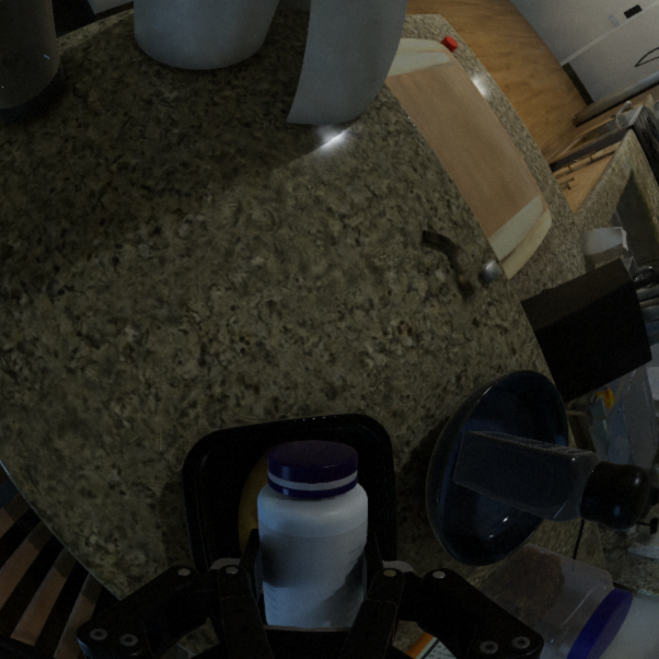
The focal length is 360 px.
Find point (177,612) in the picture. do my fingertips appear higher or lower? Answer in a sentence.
In the picture, the fingertips appear higher than point (177,612).
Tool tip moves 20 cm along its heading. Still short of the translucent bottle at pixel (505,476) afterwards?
no
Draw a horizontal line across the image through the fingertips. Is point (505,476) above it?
Yes.
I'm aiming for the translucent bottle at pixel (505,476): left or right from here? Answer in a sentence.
Pretty sure it's right.
